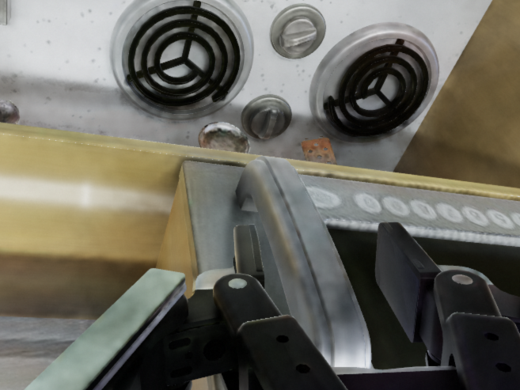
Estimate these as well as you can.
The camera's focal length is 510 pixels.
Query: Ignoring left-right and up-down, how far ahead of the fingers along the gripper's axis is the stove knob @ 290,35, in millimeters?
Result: about 332 mm
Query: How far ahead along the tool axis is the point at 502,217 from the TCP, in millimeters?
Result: about 110 mm
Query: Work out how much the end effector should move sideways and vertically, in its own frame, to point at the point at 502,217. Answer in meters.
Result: right 0.125 m; down 0.034 m
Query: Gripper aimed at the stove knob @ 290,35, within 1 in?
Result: no
